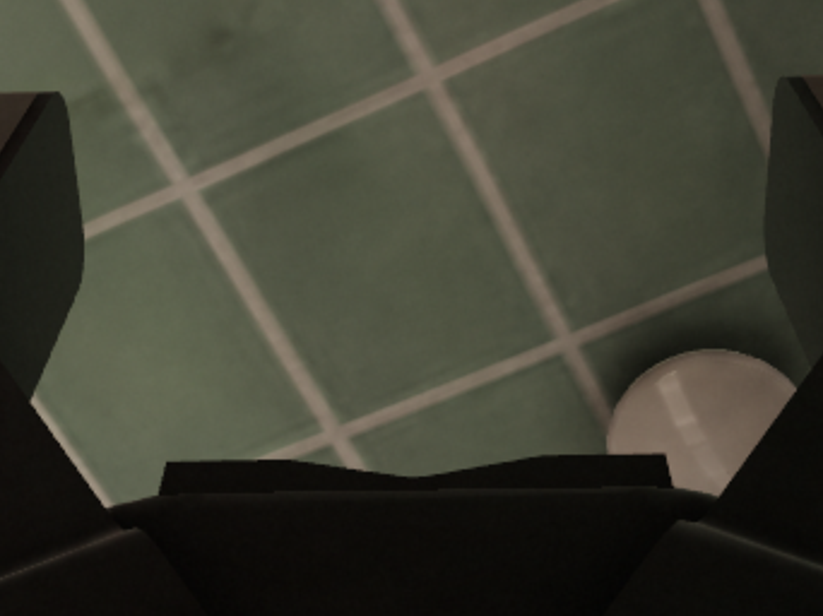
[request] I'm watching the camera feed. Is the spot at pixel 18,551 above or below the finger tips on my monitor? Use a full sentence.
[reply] The spot at pixel 18,551 appears below the finger tips in the image.
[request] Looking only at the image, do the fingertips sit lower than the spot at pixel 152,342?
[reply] No.
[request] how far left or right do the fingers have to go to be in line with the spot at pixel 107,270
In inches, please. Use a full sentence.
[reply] The off-center distance of the spot at pixel 107,270 from the gripper centerline is 1.8 in left.
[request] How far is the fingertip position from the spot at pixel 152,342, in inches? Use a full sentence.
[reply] The separation between the fingertips and the spot at pixel 152,342 measures 3.2 in.
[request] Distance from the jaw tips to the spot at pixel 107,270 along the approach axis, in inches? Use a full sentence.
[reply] Counting only the direction the gripper points, the spot at pixel 107,270 is ahead of the jaw tips by 1.9 in.
